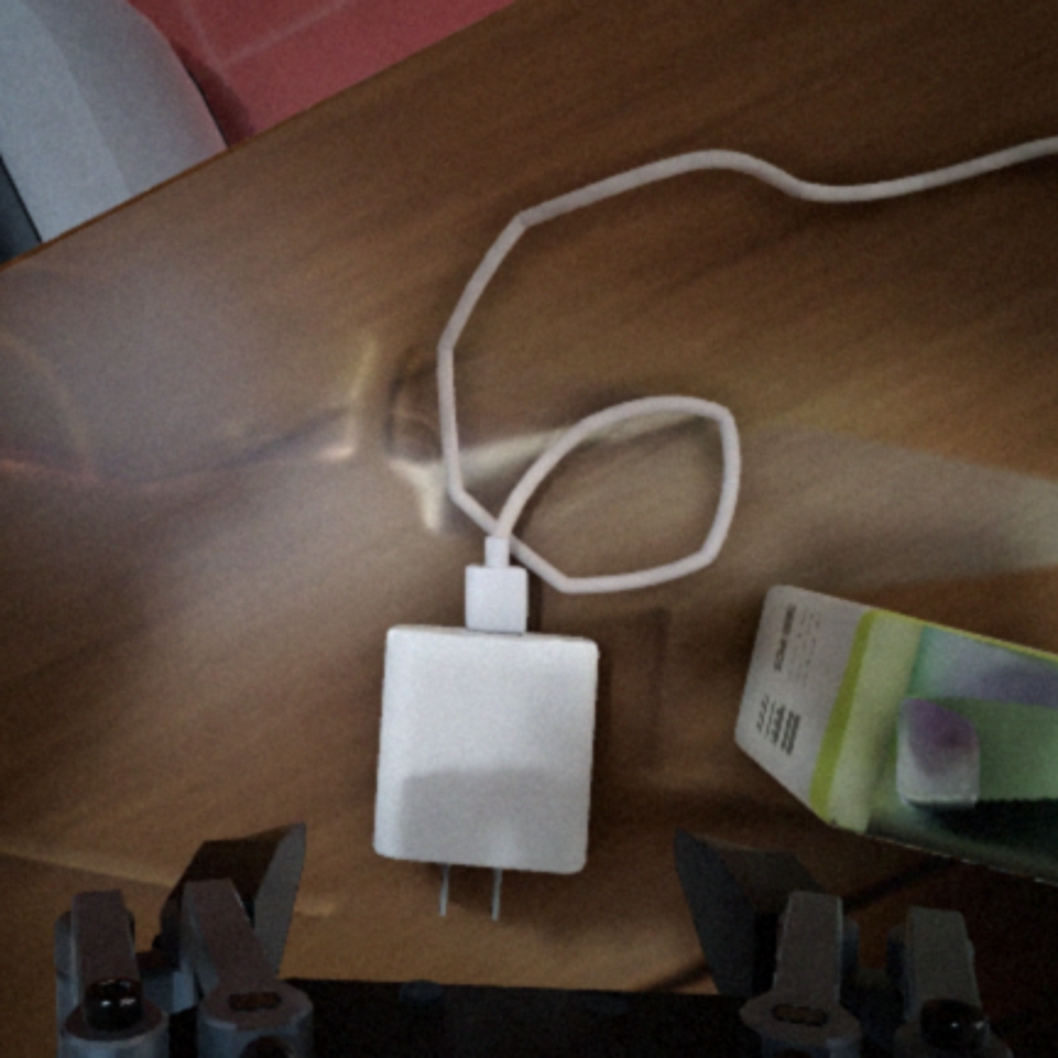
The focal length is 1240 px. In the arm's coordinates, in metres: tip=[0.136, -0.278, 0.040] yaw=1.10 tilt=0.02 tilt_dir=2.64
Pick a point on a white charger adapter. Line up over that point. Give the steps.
White charger adapter: pixel (459, 694)
Going straight down, the gripper lands at: (480, 763)
Offset right in the picture ≈ -0.005 m
Offset up in the picture ≈ 0.015 m
Picture right, in the arm's axes = (cos(yaw), sin(yaw)) = (cos(1.10), sin(1.10)) = (0.454, 0.891)
Picture up, in the arm's axes = (-sin(yaw), cos(yaw)) = (-0.891, 0.454)
Move = offset right × picture right + offset up × picture up = -0.005 × (0.454, 0.891) + 0.015 × (-0.891, 0.454) = (-0.016, 0.002) m
Goal = tip + move = (0.136, -0.278) + (-0.016, 0.002) = (0.120, -0.276) m
Distance to move = √((-0.016)² + 0.002²) = 0.016 m
Lined up already (within 0.02 m)? 0.016 < 0.02, so yes
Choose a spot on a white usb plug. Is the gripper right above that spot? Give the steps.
White usb plug: pixel (488, 591)
Going straight down, the gripper lands at: (480, 763)
Offset right in the picture ≈ 0.002 m
Offset up in the picture ≈ 0.039 m
Picture right, in the arm's axes = (cos(yaw), sin(yaw)) = (cos(1.10), sin(1.10)) = (0.454, 0.891)
Picture up, in the arm's axes = (-sin(yaw), cos(yaw)) = (-0.891, 0.454)
Move = offset right × picture right + offset up × picture up = 0.002 × (0.454, 0.891) + 0.039 × (-0.891, 0.454) = (-0.034, 0.019) m
Goal = tip + move = (0.136, -0.278) + (-0.034, 0.019) = (0.102, -0.259) m
Distance to move = √((-0.034)² + 0.019²) = 0.039 m
Lined up (within 0.02 m)? 0.039 ≥ 0.02, so no
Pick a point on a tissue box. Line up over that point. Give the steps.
Tissue box: pixel (919, 767)
Going straight down, the gripper lands at: (480, 763)
Offset right in the picture ≈ 0.080 m
Offset up in the picture ≈ 0.013 m
Picture right, in the arm's axes = (cos(yaw), sin(yaw)) = (cos(1.10), sin(1.10)) = (0.454, 0.891)
Picture up, in the arm's axes = (-sin(yaw), cos(yaw)) = (-0.891, 0.454)
Move = offset right × picture right + offset up × picture up = 0.080 × (0.454, 0.891) + 0.013 × (-0.891, 0.454) = (0.025, 0.077) m
Goal = tip + move = (0.136, -0.278) + (0.025, 0.077) = (0.161, -0.201) m
Distance to move = √(0.025² + 0.077²) = 0.081 m
Lined up already (within 0.02 m)? 0.081 ≥ 0.02, so no
